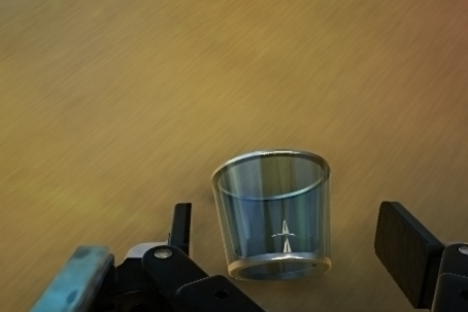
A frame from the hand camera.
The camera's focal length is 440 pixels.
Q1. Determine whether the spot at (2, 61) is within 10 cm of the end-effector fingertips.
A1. No

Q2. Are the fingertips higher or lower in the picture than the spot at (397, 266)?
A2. Higher

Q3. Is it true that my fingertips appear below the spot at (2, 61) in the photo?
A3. Yes

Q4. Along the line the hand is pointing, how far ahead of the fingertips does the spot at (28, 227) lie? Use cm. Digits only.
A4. 2.3

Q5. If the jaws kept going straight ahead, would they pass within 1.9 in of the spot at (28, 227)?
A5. No

